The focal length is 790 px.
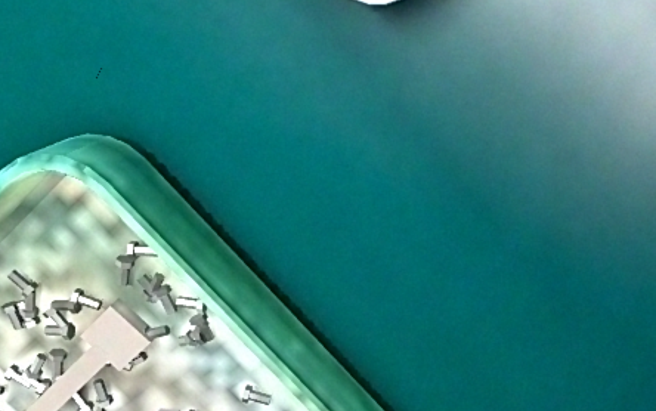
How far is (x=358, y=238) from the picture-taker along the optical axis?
9.9 cm

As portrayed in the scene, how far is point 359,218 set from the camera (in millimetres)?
98

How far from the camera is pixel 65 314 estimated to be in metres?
0.11

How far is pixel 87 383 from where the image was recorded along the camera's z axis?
111 millimetres

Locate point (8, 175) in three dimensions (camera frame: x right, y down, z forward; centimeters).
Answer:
(-3.5, -0.3, 9.0)

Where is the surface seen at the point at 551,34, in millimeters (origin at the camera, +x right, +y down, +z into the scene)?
(24, -18, 87)

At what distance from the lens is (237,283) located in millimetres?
96

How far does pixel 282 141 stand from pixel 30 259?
0.04m

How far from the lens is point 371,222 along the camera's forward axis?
0.322 ft

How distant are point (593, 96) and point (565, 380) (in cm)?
3.7

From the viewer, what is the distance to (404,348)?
10.3 cm

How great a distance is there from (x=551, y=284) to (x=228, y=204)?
4.2 centimetres

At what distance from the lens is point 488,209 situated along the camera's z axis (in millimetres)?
95

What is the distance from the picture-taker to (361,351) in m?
0.10

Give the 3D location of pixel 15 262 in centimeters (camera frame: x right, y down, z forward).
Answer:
(-4.1, 0.8, 10.6)

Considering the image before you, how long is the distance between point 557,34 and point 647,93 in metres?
0.01
